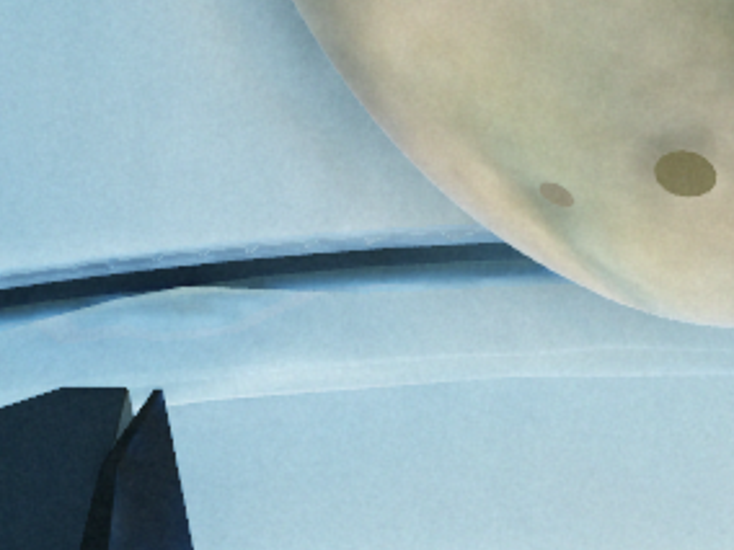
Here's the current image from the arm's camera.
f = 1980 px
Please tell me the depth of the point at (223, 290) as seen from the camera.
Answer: 15.0 cm
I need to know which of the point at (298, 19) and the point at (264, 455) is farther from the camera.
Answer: The point at (264, 455)
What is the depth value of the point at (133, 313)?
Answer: 15.0 cm
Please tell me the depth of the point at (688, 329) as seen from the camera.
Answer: 15.1 cm
